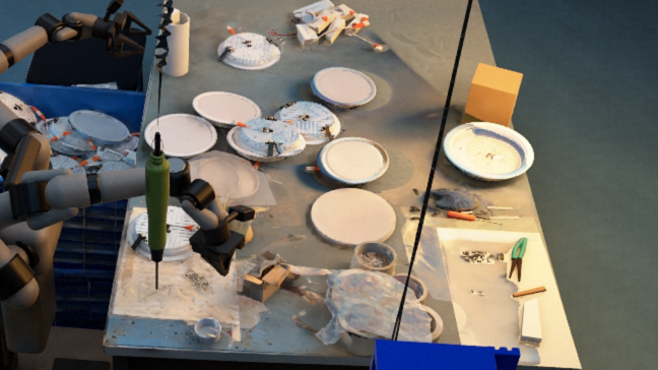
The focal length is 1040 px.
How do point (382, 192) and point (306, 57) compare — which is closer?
point (382, 192)

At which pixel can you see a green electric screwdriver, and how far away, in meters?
[152,167], 1.850 meters

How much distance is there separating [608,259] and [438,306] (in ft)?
5.34

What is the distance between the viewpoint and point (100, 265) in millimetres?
2914

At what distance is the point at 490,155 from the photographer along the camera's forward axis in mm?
2644

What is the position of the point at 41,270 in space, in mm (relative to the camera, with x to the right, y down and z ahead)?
(-648, 193, 2334)

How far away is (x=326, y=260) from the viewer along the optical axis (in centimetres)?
232.2

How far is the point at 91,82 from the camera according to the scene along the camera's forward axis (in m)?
3.27

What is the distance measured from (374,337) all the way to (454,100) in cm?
98.8

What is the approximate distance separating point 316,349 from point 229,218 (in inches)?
12.68

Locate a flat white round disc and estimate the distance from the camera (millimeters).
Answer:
(355,223), 2406 millimeters

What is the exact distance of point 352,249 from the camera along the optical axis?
2.36 m

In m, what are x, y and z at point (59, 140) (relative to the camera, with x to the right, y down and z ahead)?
(-0.763, -0.125, 2.938)

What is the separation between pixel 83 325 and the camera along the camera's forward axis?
9.939 feet

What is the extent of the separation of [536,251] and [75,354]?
128.4 cm

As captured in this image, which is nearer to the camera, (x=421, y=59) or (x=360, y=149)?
(x=360, y=149)

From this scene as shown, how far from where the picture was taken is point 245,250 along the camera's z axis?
231.8 cm

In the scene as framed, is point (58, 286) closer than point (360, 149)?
No

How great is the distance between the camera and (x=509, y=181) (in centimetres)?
261.7

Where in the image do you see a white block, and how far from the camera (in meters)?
(531, 309), 2.248 meters
